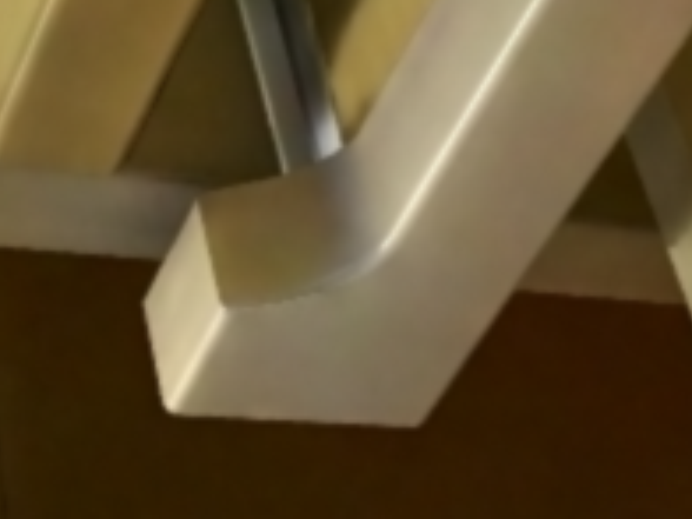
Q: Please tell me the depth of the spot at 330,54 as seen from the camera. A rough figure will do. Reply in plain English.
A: 32cm from the camera.
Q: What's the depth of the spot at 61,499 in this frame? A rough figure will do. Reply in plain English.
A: Around 42cm.
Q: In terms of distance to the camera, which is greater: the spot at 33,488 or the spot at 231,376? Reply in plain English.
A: I'd go with the spot at 33,488.
